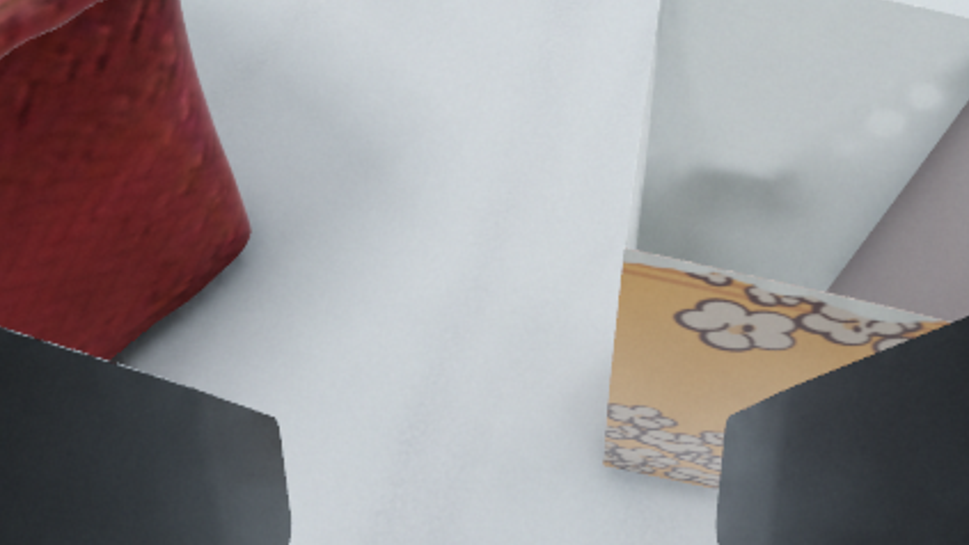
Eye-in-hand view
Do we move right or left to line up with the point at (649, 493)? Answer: right
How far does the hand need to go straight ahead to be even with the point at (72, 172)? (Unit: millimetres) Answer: 195
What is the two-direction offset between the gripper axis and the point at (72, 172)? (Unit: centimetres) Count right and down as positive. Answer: -13.2, 5.6
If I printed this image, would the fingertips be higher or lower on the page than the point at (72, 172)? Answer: lower
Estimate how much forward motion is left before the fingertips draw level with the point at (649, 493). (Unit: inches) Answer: 8.2
